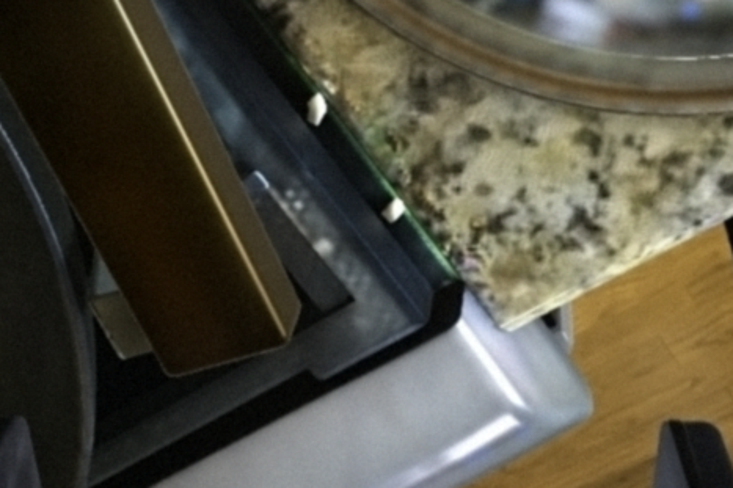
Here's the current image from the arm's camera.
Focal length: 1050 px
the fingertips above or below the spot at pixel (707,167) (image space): below
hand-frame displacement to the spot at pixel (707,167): right: 9 cm, down: 4 cm, forward: 16 cm
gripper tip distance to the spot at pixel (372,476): 21 cm
